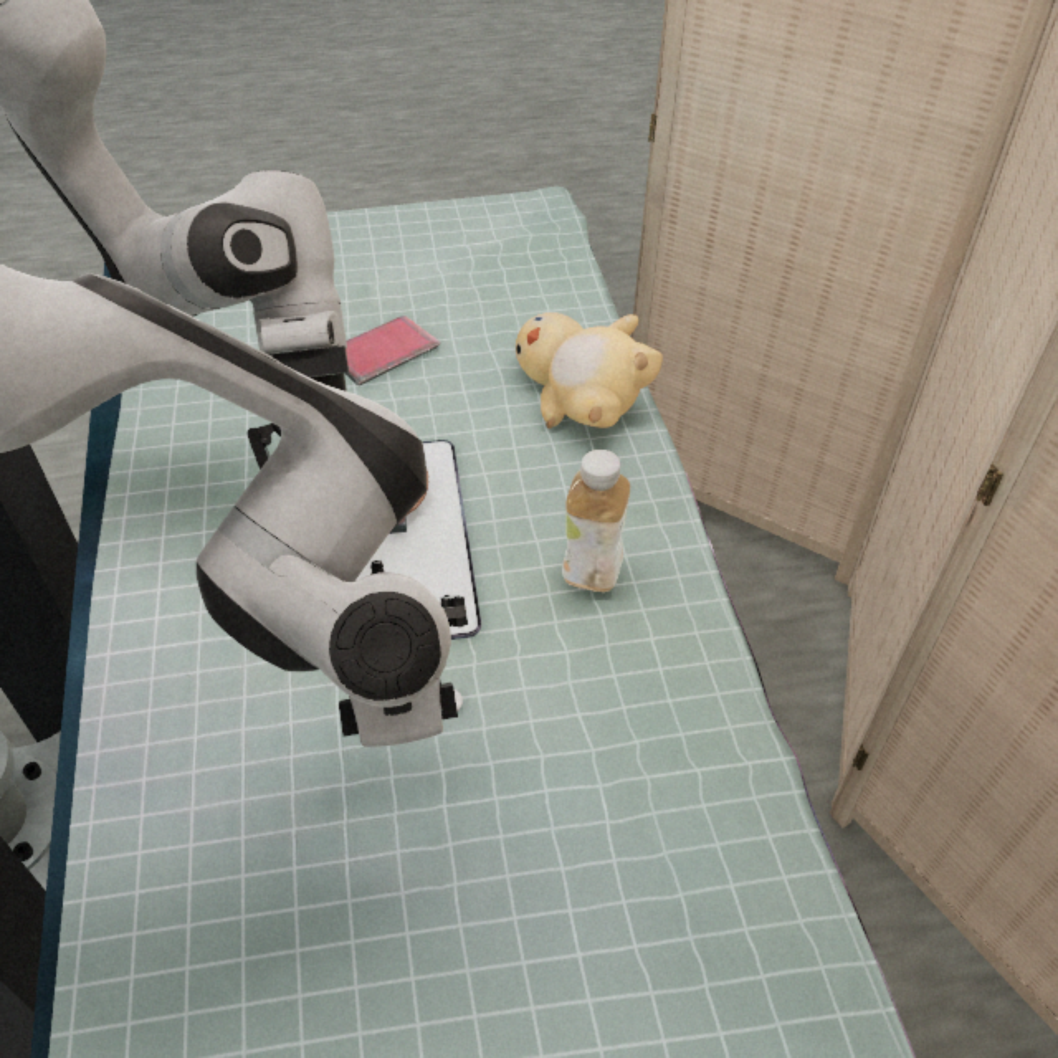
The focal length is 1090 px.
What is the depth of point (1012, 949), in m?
1.53
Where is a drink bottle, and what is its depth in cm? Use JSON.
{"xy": [600, 533], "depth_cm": 111.0}
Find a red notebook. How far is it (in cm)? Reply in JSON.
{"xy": [404, 346], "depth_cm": 145.1}
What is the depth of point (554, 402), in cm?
135.5
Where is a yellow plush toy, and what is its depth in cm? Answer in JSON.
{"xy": [600, 390], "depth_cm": 129.6}
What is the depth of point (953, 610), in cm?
133.4
